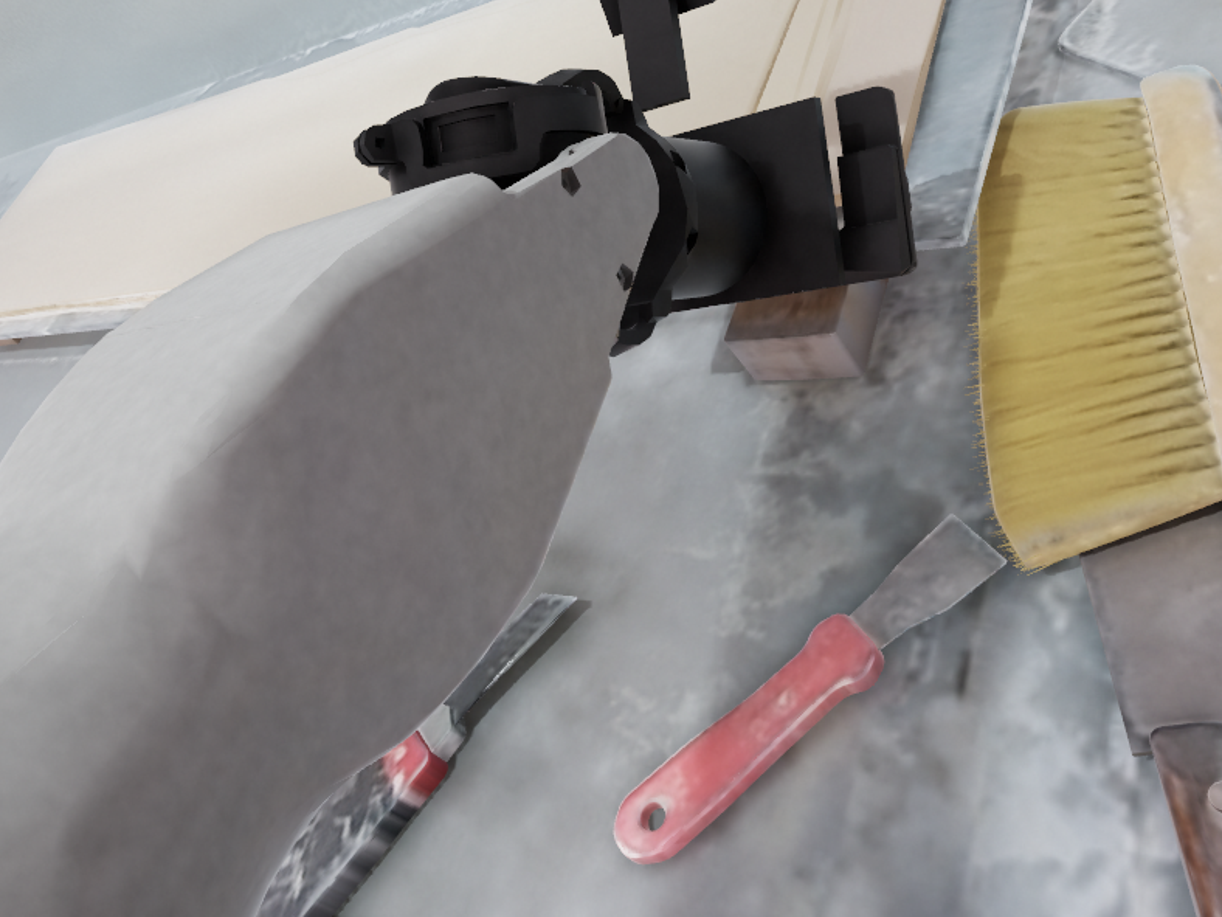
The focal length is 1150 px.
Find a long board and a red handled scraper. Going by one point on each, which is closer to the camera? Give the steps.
Long board: at (957, 96), depth ≈ 50.1 cm
Red handled scraper: at (779, 714), depth ≈ 41.9 cm
Depths: 41.9 < 50.1
Answer: red handled scraper
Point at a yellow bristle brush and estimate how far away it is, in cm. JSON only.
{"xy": [1089, 356], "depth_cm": 41.1}
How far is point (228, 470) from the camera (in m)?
0.210
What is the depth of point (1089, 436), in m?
0.392
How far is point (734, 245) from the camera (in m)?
0.396
